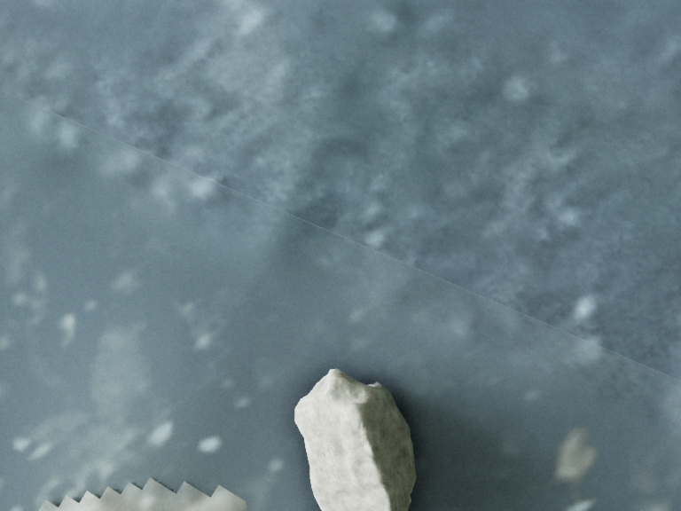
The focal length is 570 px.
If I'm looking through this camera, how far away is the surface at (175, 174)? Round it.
around 0.14 m
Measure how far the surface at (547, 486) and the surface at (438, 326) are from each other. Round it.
around 0.05 m
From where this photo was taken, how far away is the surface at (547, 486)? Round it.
around 0.15 m
